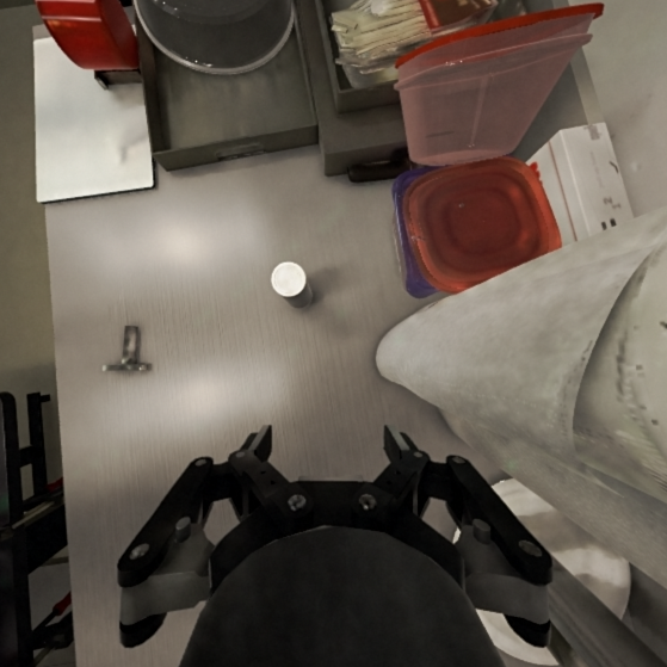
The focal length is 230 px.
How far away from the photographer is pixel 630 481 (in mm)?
109

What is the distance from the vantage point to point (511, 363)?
0.114 metres

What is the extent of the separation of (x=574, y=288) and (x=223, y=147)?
17.74 inches

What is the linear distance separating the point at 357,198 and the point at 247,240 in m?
0.187

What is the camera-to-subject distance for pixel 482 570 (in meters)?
0.079

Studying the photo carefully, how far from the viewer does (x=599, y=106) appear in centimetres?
27.5

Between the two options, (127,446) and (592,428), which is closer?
(592,428)

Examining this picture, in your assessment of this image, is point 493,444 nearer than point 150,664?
Yes

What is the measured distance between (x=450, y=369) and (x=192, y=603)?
15.7cm

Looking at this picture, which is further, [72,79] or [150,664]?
[72,79]

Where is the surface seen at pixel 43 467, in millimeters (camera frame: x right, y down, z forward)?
(-1493, 675, 1126)

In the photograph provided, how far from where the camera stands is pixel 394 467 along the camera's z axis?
11.4 cm

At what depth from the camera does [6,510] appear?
32.4cm

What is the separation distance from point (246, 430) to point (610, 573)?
20.29 inches

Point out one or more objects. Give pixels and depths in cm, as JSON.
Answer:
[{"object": "gray tray", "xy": [190, 111], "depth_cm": 36.2}, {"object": "plastic container", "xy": [457, 123], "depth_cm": 23.4}]

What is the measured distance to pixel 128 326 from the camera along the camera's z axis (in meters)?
0.334

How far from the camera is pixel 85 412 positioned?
340 millimetres

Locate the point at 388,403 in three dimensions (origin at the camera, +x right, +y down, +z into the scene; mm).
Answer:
(77, 101, 353)
